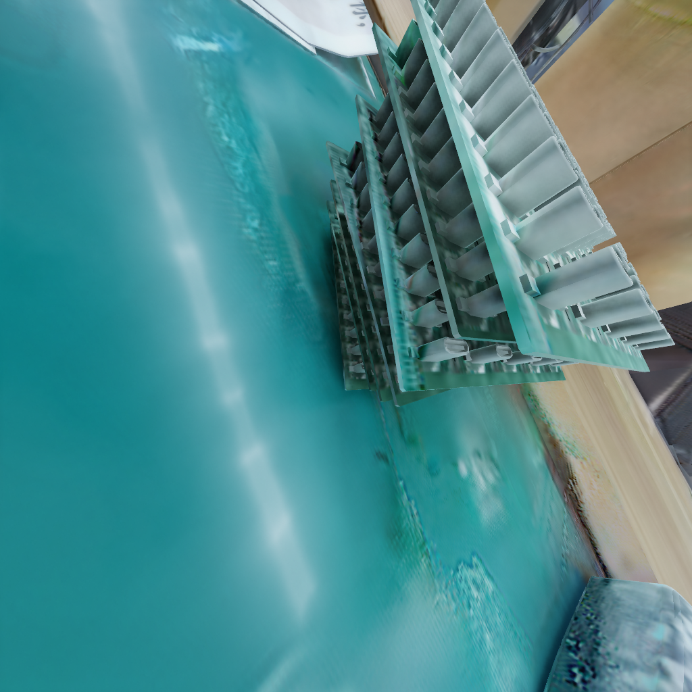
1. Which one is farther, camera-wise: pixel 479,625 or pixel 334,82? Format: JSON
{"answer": "pixel 334,82"}
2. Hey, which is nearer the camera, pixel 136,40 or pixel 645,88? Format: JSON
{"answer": "pixel 136,40"}
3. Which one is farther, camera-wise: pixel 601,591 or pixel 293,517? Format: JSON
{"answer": "pixel 601,591"}
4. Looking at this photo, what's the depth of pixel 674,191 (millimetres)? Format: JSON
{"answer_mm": 106}
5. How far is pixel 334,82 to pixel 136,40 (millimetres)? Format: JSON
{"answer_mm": 120}
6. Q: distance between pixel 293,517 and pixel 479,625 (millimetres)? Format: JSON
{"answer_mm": 96}
